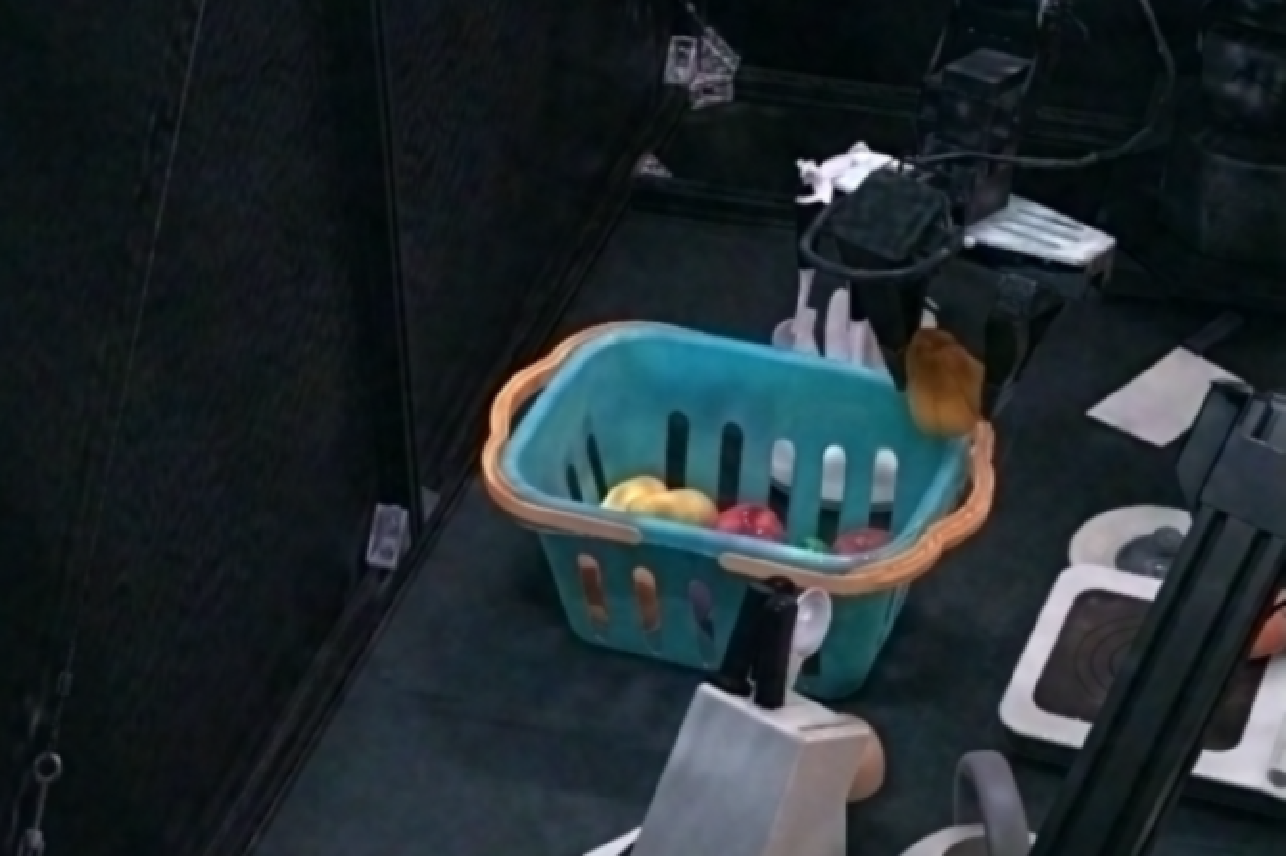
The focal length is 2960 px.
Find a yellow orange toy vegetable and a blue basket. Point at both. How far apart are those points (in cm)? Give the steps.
Yellow orange toy vegetable: pixel (952, 380), depth ≈ 157.7 cm
Blue basket: pixel (793, 390), depth ≈ 170.6 cm
Gap across the image ≈ 7.4 cm
Depth gap = 170.6 − 157.7 = 12.9 cm
Distance = √(gap across the image² + depth gap²) = √(7.4² + 12.9²) = 14.9 cm
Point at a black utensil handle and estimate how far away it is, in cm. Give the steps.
Location: (747, 634)
Edges: (725, 692), (772, 589)
Apparent size = √((772 − 725)² + (692 − 589)²) = 113 px
Actual size ≈ 5.6 cm
Distance from the camera = focal length × actual size / apparent size = 2960 × 5.6 / 113 = 146.7 cm
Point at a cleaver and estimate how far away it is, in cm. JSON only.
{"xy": [1156, 402], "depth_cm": 186.7}
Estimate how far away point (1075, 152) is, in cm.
212.5
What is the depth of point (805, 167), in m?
1.74
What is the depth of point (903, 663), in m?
1.68
